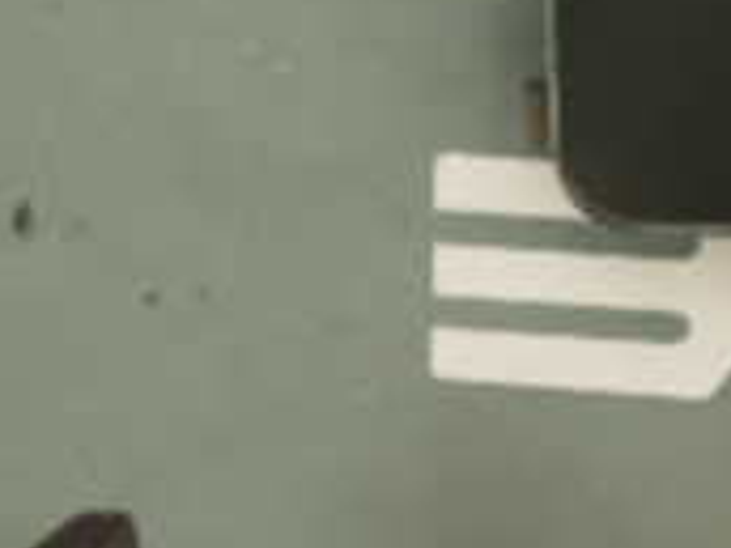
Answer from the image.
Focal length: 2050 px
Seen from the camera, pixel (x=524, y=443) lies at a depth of 23.0 cm.
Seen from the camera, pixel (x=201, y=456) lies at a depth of 23.7 cm.
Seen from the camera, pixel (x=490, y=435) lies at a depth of 23.0 cm.
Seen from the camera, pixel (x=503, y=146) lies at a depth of 20.9 cm.
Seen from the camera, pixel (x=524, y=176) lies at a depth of 21.0 cm.
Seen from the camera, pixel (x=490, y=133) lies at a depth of 20.8 cm.
